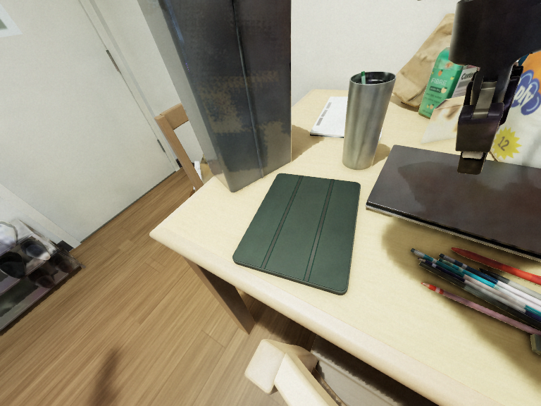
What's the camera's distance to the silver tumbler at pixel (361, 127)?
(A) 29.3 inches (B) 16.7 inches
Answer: B
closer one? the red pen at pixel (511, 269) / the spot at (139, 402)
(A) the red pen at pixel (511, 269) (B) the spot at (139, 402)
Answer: A
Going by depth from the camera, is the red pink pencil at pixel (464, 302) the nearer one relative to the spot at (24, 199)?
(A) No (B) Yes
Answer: B
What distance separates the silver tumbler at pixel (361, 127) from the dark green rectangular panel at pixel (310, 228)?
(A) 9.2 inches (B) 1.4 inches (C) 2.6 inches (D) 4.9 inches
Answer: A
